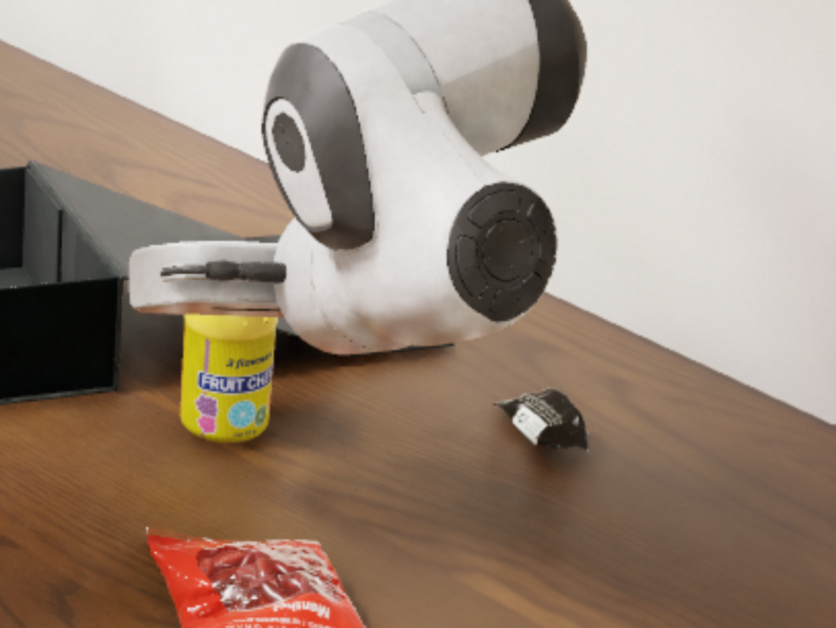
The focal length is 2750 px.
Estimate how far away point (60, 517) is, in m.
1.63
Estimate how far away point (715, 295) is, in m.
1.95
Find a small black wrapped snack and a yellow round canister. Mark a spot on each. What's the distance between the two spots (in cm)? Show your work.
Small black wrapped snack: pixel (538, 414), depth: about 176.3 cm
Yellow round canister: pixel (246, 357), depth: about 170.0 cm
Gap across the image: about 19.0 cm
Depth gap = 176.3 - 170.0 = 6.3 cm
Total distance = sqrt(gap across the image^2 + depth gap^2) = sqrt(19.0^2 + 6.3^2) = 20.0 cm
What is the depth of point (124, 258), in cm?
178.9
